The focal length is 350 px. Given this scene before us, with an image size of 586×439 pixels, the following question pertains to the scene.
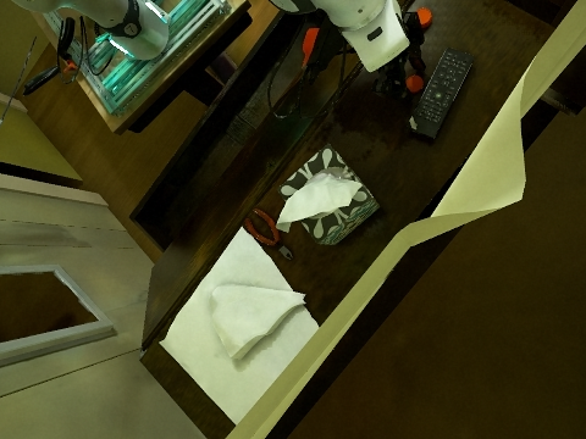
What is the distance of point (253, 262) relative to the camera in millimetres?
719

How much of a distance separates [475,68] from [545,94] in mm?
449

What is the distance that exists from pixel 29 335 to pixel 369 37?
4.229 feet

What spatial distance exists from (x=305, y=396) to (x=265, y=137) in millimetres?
1376

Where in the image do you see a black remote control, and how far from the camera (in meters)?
(430, 104), 0.603 meters

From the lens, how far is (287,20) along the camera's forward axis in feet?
3.589

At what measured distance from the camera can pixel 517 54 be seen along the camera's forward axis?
1.916 feet

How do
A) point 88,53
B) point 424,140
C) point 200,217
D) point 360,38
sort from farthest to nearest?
point 88,53 → point 200,217 → point 424,140 → point 360,38

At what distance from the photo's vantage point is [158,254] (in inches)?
82.10

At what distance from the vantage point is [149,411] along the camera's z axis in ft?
4.174

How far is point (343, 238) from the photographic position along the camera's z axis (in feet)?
2.172

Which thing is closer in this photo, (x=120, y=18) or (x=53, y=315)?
(x=120, y=18)

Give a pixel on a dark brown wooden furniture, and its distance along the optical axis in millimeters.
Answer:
(270, 160), 779 millimeters

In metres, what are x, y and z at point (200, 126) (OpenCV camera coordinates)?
(-0.284, -0.292, 1.134)

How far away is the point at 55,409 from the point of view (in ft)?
3.525

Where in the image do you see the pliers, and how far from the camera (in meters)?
(271, 223), 0.703 meters

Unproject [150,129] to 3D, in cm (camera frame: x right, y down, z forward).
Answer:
(-83.0, -53.0, 217.1)

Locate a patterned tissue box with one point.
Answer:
(330,207)

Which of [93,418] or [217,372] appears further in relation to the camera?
[93,418]

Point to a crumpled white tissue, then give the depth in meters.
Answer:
[231, 303], 0.704 meters

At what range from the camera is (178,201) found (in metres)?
1.239

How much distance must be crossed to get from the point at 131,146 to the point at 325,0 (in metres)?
2.050
